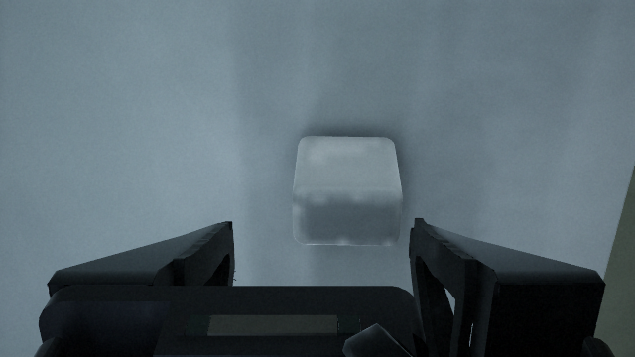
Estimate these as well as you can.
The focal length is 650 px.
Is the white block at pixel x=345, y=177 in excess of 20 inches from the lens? no
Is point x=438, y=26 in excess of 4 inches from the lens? yes
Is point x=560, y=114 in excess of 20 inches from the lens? no
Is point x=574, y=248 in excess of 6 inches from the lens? yes
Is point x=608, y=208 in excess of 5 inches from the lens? yes
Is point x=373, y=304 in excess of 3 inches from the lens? yes
